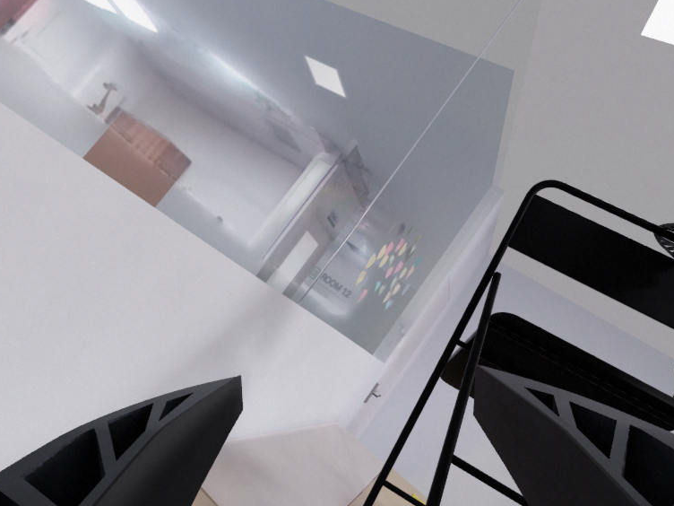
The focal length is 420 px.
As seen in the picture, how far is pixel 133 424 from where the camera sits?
9.4cm

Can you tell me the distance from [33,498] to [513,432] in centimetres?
9.5

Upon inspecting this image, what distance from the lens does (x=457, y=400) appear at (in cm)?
65.8

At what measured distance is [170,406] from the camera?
101mm

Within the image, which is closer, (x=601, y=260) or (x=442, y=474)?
(x=442, y=474)

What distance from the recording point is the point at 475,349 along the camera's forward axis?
736 millimetres

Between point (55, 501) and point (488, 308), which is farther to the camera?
point (488, 308)

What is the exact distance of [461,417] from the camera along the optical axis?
2.076 ft

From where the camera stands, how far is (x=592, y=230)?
89.2 cm

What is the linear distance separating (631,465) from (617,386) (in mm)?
830

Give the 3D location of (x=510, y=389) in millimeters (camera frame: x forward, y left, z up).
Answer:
(100, -41, -32)

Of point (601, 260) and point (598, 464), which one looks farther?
point (601, 260)

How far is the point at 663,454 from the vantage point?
0.076 metres

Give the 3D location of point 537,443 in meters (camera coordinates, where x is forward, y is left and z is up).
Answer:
(0.089, -0.042, -0.040)

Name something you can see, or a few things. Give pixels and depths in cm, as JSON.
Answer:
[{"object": "black seat", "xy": [550, 359], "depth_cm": 77.7}]

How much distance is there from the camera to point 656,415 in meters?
0.742

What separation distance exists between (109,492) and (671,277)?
1069mm

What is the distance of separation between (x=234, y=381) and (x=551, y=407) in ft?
0.263
